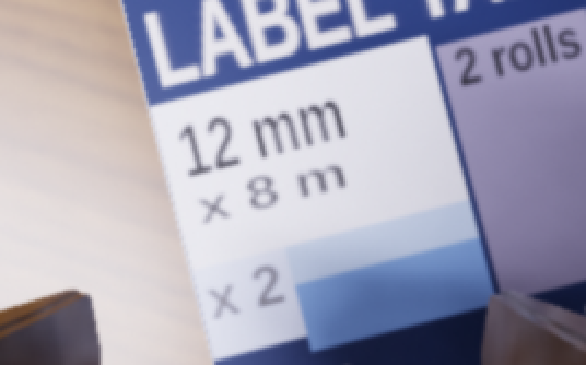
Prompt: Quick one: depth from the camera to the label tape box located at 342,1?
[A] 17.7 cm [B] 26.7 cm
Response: [A]

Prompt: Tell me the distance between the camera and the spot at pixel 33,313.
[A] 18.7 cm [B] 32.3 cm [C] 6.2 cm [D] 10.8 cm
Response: [D]

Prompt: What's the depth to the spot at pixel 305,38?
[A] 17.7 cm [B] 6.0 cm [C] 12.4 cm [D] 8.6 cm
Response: [A]

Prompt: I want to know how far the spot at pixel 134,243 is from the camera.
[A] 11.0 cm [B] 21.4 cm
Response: [B]

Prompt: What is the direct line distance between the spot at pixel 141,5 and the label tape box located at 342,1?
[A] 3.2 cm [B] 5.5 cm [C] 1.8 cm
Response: [A]

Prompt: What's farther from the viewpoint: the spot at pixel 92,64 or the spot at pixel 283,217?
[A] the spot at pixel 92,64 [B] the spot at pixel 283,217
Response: [A]

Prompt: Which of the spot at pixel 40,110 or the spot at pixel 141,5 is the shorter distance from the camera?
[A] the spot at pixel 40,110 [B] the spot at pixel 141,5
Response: [B]

